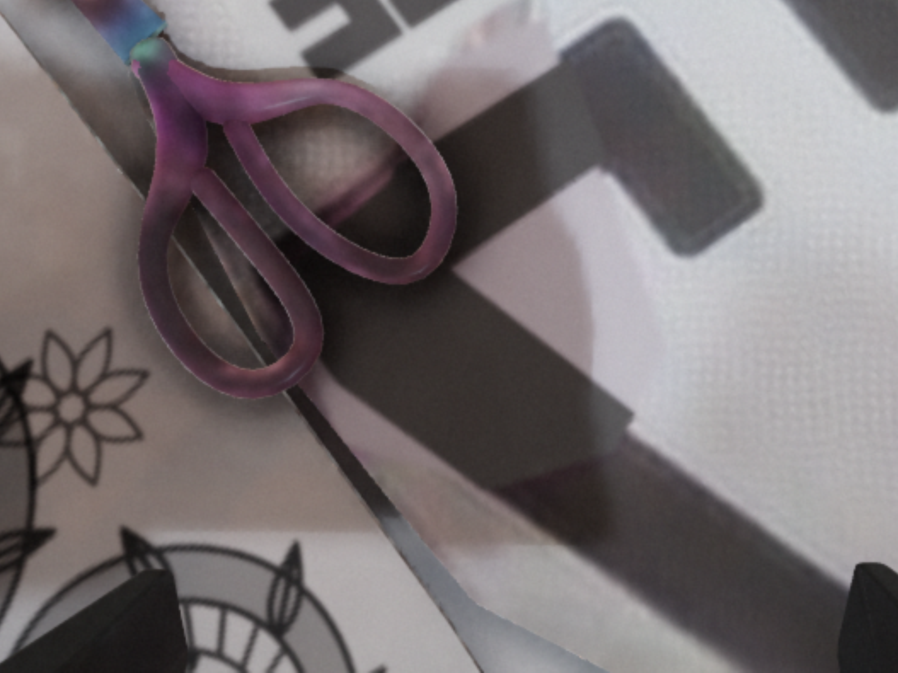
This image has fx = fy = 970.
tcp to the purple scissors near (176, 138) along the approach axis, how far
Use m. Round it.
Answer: Close to 0.09 metres.
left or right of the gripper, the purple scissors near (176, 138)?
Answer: My answer: left.
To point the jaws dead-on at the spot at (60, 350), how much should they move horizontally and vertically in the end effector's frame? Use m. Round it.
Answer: It's 0.09 metres to the left and 0.01 metres down in the gripper's frame.
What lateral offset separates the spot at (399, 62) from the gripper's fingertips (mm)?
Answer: Probably 25 millimetres to the left.
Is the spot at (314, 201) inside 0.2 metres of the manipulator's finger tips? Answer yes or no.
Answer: yes
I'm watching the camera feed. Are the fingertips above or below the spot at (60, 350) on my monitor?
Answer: The fingertips appear below the spot at (60, 350) in the image.
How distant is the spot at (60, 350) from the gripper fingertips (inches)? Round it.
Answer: I estimate 5 inches.
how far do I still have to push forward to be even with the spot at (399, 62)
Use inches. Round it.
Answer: Roughly 4 inches ahead of the tips.
